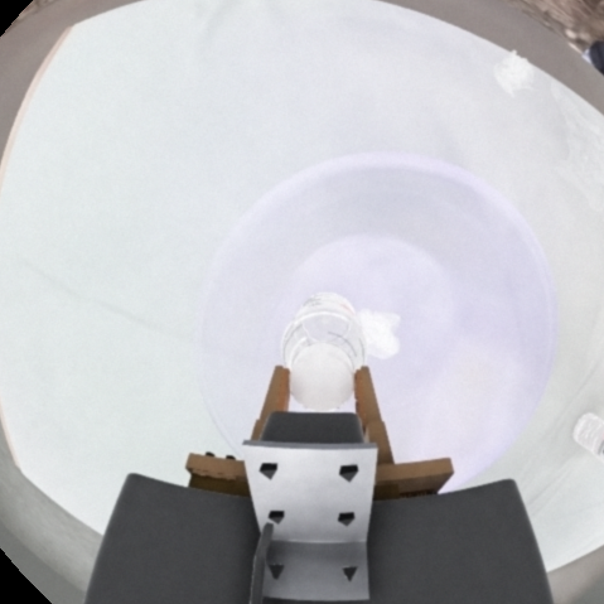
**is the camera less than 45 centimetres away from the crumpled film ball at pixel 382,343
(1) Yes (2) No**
(1) Yes

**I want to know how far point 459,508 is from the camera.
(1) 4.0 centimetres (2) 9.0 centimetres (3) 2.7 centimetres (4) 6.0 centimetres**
(4) 6.0 centimetres

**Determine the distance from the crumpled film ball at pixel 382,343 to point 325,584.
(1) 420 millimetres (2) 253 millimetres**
(2) 253 millimetres

